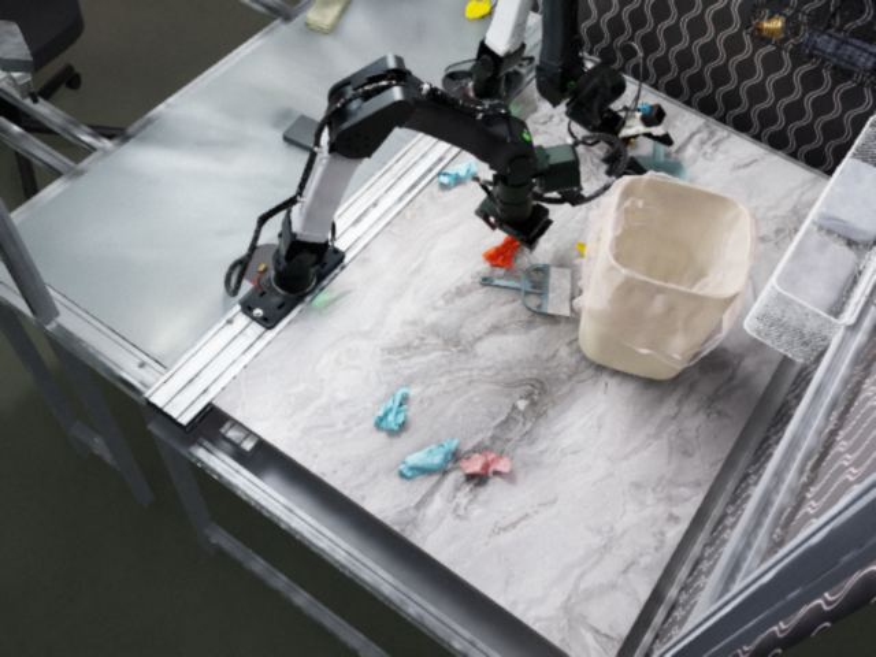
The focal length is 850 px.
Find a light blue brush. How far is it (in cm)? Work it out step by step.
Location: (550, 296)
Endpoints: (484, 285), (570, 290)
Size in the image = √((570 − 484)² + (290 − 285)²) = 86 px
Real size ≈ 15.0 cm
Distance from the camera = focal length × real size ÷ size in the image = 850 × 15.0 ÷ 86 = 148.3 cm
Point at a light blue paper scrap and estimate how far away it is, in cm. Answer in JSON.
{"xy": [471, 166], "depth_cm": 162.6}
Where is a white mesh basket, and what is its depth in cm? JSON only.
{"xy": [853, 286], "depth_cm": 113.1}
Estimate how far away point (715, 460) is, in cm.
133.0
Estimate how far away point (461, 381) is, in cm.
137.1
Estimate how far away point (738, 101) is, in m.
1.773
